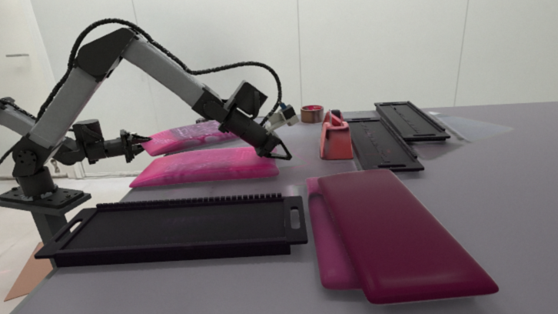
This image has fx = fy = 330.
distance from the black rack at pixel [117, 225] to the brown packing tape roll at pixel [313, 115] is roughly 81 cm
The black rack at pixel [117, 225] lies at roughly 64 cm from the camera.
The camera depth at the spot at [42, 117] is 72 cm.
The camera's distance to the brown packing tape roll at pixel [313, 115] comes out to 126 cm.
Measured from the camera, the spot at [160, 165] is 91 cm away.
The distance between the lens and the red tape dispenser at pixel [337, 142] is 91 cm.
